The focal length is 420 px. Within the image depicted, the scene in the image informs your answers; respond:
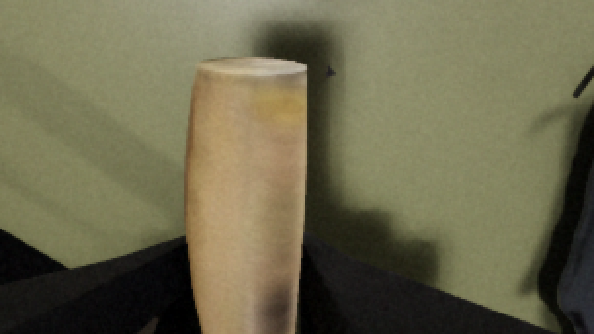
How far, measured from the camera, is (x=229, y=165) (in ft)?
0.232

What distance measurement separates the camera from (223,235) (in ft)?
0.246

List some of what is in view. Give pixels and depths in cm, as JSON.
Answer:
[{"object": "wooden tool handle", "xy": [249, 153], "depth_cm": 7.0}]

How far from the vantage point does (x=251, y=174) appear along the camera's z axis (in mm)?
71

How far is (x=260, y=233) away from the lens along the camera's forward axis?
76 mm

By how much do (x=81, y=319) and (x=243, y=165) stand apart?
0.033m

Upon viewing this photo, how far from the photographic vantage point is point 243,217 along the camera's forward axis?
7.4 centimetres

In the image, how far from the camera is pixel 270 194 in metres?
0.074

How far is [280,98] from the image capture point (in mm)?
70

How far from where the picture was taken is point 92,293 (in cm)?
4.9

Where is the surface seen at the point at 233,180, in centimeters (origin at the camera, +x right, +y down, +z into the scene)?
(-1.1, 0.2, 7.1)

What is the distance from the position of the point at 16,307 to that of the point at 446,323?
41 mm

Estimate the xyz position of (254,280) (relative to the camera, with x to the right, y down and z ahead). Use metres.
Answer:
(-0.008, 0.021, 0.079)
